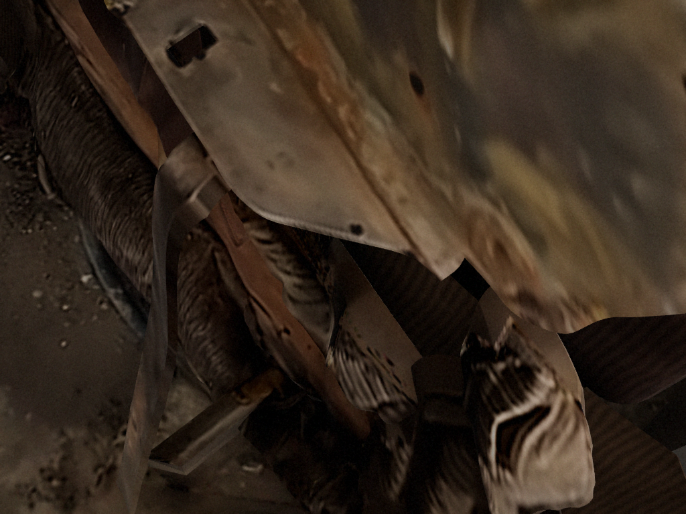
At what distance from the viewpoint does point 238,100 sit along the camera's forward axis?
14.28 inches

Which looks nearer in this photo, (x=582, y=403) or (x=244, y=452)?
(x=582, y=403)

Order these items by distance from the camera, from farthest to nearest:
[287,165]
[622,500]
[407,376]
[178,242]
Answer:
1. [622,500]
2. [407,376]
3. [178,242]
4. [287,165]

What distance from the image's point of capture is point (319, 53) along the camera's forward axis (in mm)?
362

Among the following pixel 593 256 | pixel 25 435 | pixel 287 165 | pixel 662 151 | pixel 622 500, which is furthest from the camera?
pixel 25 435

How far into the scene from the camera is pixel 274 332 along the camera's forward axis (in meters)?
0.683

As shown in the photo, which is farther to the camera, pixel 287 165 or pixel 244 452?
pixel 244 452

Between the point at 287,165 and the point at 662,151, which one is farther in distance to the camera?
the point at 287,165

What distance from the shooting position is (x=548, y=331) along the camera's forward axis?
35.3 cm

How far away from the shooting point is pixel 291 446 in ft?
2.184

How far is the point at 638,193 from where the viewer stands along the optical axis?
211 mm

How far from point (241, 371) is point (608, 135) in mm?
548

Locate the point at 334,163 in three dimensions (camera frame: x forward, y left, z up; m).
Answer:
(0.345, 0.004, 0.042)

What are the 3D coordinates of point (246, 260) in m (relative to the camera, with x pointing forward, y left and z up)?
(0.687, 0.085, -0.003)

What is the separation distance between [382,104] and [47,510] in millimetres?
535

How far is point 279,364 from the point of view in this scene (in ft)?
2.240

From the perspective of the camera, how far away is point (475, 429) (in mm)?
394

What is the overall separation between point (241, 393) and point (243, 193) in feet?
1.298

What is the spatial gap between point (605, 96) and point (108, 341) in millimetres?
642

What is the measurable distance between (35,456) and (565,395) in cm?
53.2

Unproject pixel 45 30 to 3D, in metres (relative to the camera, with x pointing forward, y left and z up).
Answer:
(0.786, 0.302, 0.231)

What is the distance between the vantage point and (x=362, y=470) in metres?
0.558

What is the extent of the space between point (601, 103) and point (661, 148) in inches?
0.81
